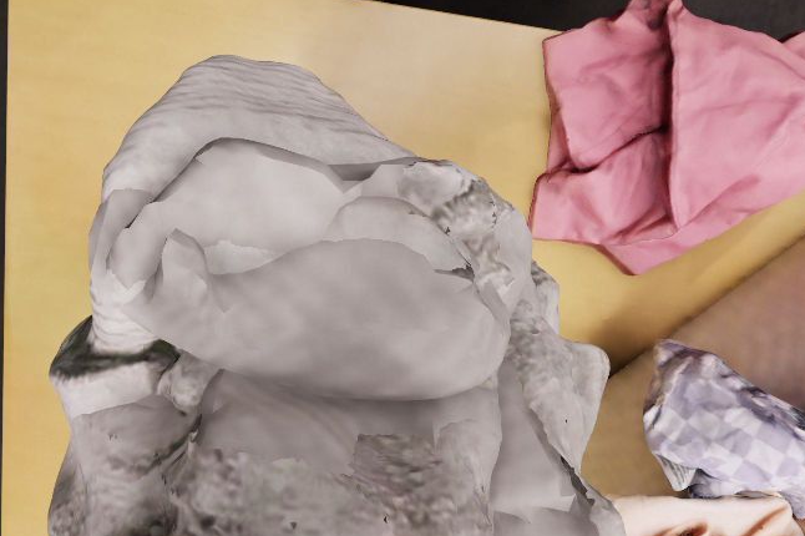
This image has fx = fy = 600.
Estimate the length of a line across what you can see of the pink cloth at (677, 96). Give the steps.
True span ≈ 18.0 cm
Opposite edges: (664, 261), (685, 7)
Apparent span = √((685 − 664)² + (261 − 7)²) = 255 px
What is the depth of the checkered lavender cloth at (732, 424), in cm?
34.4
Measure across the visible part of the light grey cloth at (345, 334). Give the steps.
True span ≈ 12.9 cm
Opposite edges: (68, 334), (558, 334)
Apparent span = 558 − 68 = 490 px
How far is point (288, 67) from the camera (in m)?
0.17
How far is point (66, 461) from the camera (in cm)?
16.7
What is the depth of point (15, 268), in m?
0.49
